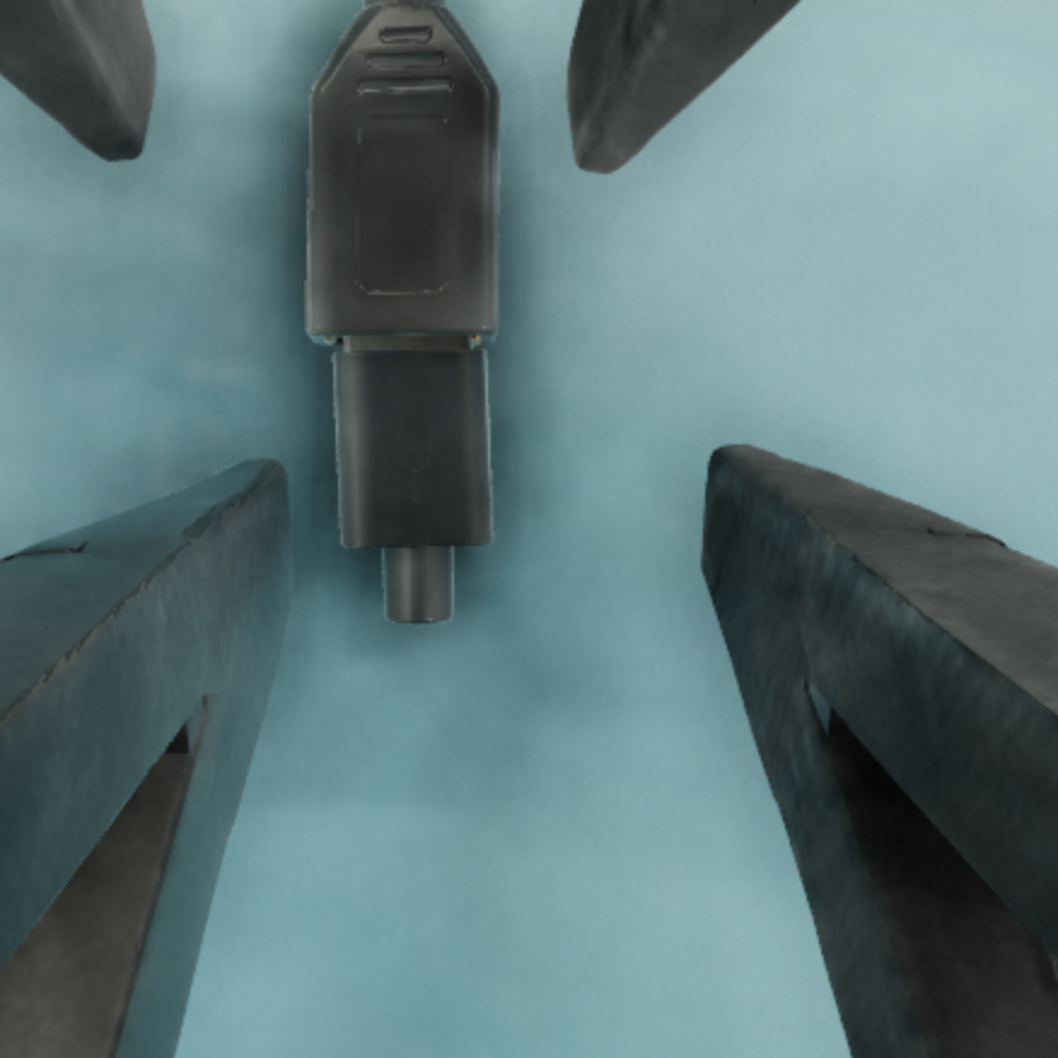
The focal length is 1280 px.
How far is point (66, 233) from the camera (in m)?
0.125
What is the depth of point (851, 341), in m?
0.126
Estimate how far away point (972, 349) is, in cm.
12.6
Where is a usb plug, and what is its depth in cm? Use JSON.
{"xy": [411, 402], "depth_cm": 11.7}
